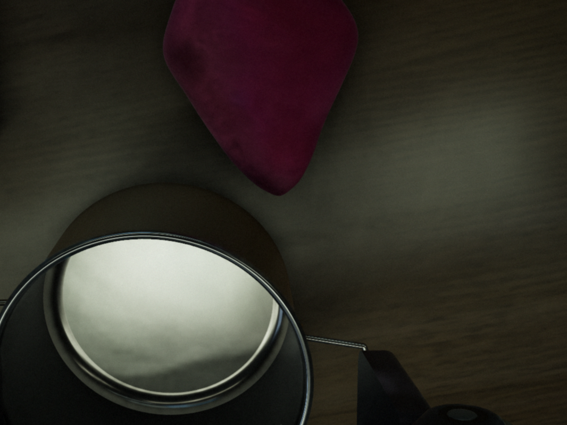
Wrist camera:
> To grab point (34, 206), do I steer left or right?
left
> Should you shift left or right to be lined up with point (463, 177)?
right
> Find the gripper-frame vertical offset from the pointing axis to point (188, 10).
up: 8.8 cm
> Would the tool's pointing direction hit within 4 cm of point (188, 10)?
no
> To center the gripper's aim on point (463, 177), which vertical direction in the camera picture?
up
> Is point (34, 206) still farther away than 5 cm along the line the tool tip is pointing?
yes
